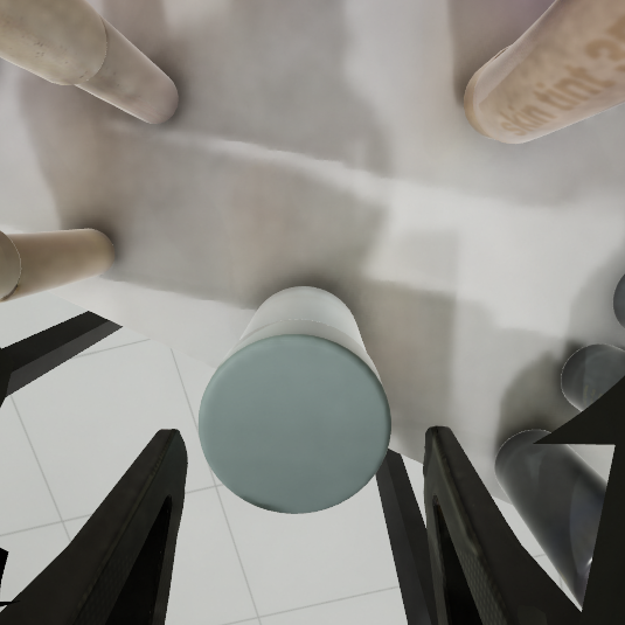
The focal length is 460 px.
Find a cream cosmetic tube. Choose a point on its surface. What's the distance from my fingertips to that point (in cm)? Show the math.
Where the fingertips would meet: pixel (304, 439), depth ≈ 11.7 cm
Cream cosmetic tube: pixel (125, 89), depth ≈ 11.5 cm
Ahead = object depth - fingertip depth = 11.5 - 11.7 = -0.2 cm
Right of the fingertips ≈ -4.5 cm
Down from the fingertips ≈ -8.8 cm
Total distance = √(ahead² + right² + down²) = √((-0.2)² + (-4.5)² + (-8.8)²) = 9.9 cm
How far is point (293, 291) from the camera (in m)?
0.152
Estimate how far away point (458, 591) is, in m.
0.100
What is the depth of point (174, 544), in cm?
11.1
